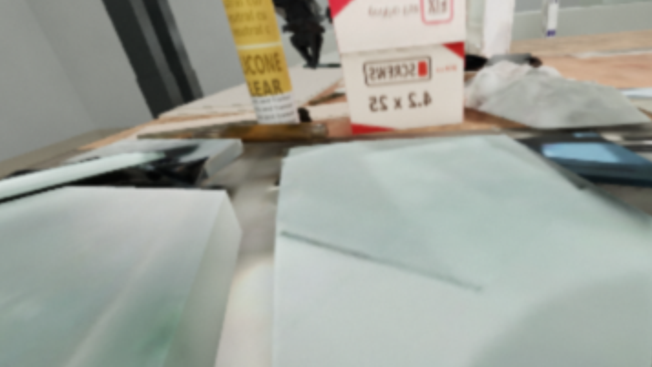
### Ranking the sealant tube at [251, 33] and the spot at pixel [331, 294] by distance from the camera, which comes out farther?
Of the two, the sealant tube at [251, 33] and the spot at pixel [331, 294], the farther is the sealant tube at [251, 33].

### Taking depth into account, what's the distance between the sealant tube at [251, 33] and the clear plastic bag at [508, 84]?
Taking depth into account, the sealant tube at [251, 33] and the clear plastic bag at [508, 84] are 28.5 centimeters apart.

### please estimate depth for the clear plastic bag at [508, 84]
As far as I can tell, the clear plastic bag at [508, 84] is 38.2 centimeters from the camera.

### What's nearer the camera in this picture, the spot at pixel [212, 238] or the spot at pixel [117, 302]?
The nearer to the camera, of the spot at pixel [212, 238] and the spot at pixel [117, 302], is the spot at pixel [117, 302].

### Please estimate how far the spot at pixel [117, 302] lies from the spot at pixel [399, 150].
The 3D distance between the spot at pixel [117, 302] and the spot at pixel [399, 150] comes to 21.5 centimeters.

### How far does the spot at pixel [147, 280] lie from the point of view of this shot?
Measured from the camera, the spot at pixel [147, 280] is 15.2 centimeters away.

